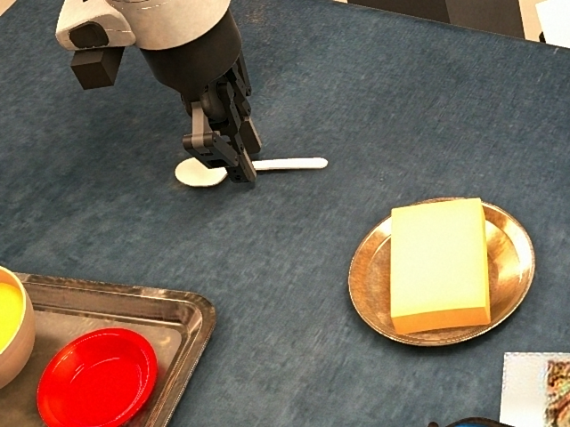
<question>Distance, the red plate @ x=120, y=378 to the yellow sponge @ x=448, y=235? Use a full sentence.</question>
<answer>Taking depth into account, the red plate @ x=120, y=378 and the yellow sponge @ x=448, y=235 are 273 millimetres apart.</answer>
<question>How do the surface at x=325, y=401 and the surface at x=126, y=197 compare, which is closer to the camera? Use a full sentence.</question>
<answer>In the comparison between the surface at x=325, y=401 and the surface at x=126, y=197, the closer to the camera is the surface at x=325, y=401.</answer>
<question>What's the camera depth reading for the yellow sponge @ x=448, y=235? Use a full sentence.</question>
<answer>The yellow sponge @ x=448, y=235 has a depth from the camera of 857 millimetres.</answer>
<question>the surface at x=402, y=310 further than 340 millimetres from cam
True or false?</question>
<answer>true</answer>
<question>Estimate the extra distance from the camera to the surface at x=93, y=147 compared with the surface at x=255, y=397. Use a full sentence.</question>
<answer>Measured from the camera, the surface at x=93, y=147 sits behind the surface at x=255, y=397 by 237 millimetres.</answer>
